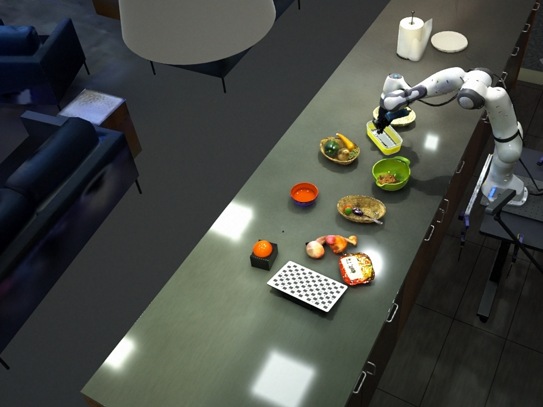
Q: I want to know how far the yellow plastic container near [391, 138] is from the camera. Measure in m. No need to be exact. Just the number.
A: 3.1
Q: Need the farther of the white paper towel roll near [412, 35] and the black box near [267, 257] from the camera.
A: white paper towel roll
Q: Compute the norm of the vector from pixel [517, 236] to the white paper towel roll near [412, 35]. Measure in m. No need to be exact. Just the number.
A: 1.5
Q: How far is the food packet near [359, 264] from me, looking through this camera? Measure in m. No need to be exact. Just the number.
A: 2.5
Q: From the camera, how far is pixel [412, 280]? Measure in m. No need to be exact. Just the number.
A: 3.0
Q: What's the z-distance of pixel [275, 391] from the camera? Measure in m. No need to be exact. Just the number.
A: 2.2
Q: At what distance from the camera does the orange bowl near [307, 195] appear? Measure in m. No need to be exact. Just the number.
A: 2.9
